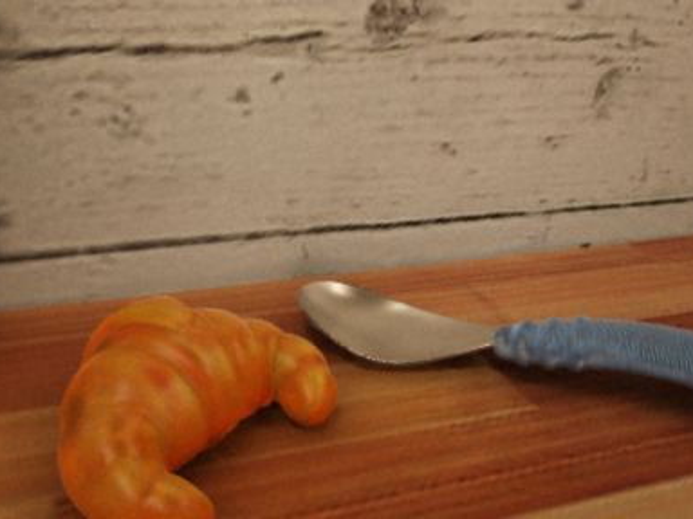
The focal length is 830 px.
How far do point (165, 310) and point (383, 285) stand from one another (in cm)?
9.6

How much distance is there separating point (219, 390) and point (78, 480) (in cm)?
2.9

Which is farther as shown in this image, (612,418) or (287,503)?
(612,418)

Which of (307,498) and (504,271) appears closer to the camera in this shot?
(307,498)

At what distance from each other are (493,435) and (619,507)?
2.9 cm

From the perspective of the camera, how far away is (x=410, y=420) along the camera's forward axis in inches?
6.92

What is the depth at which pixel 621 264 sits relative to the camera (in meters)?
0.265

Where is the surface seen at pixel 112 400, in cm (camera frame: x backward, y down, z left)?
(-14.1, 2.4, 4.0)

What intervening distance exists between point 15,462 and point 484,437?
0.093m

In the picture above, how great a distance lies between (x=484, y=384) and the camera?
19.1 cm

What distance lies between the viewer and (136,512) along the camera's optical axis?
130 millimetres

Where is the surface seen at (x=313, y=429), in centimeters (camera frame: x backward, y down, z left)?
(-17.0, 3.5, 0.7)

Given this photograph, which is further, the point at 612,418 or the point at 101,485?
the point at 612,418

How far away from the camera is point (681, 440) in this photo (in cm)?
17.6

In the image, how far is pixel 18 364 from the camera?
7.29 inches

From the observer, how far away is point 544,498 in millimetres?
155

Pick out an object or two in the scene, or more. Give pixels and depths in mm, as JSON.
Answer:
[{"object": "orange toy croissant", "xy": [172, 402], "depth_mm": 144}]

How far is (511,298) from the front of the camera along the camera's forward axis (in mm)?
236
